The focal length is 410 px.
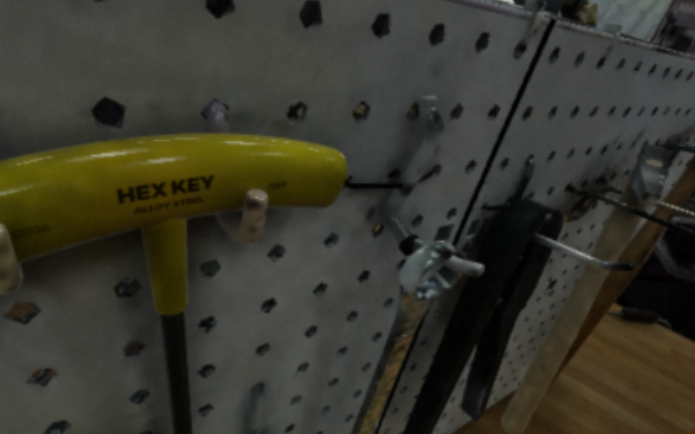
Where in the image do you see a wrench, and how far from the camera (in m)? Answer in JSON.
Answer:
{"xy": [413, 268], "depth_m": 0.145}

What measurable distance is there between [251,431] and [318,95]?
156 mm

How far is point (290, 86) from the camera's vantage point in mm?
117

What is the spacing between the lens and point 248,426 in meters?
0.185

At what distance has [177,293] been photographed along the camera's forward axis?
4.06 inches

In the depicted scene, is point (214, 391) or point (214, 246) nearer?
point (214, 246)

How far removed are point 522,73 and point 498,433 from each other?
44.7 cm

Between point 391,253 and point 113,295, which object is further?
point 391,253

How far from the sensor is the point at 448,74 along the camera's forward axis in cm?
15.5

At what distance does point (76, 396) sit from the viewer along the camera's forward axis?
0.119m

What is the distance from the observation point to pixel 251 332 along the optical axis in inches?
6.22

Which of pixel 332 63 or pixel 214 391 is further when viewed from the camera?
pixel 214 391

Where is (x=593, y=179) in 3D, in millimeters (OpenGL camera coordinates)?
(177, 26, -311)

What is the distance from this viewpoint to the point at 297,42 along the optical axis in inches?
4.40

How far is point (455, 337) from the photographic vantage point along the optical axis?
245mm

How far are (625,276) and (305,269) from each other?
35.8 cm

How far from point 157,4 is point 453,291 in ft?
0.725

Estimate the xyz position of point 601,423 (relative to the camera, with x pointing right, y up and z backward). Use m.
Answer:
(0.328, -0.269, -0.528)
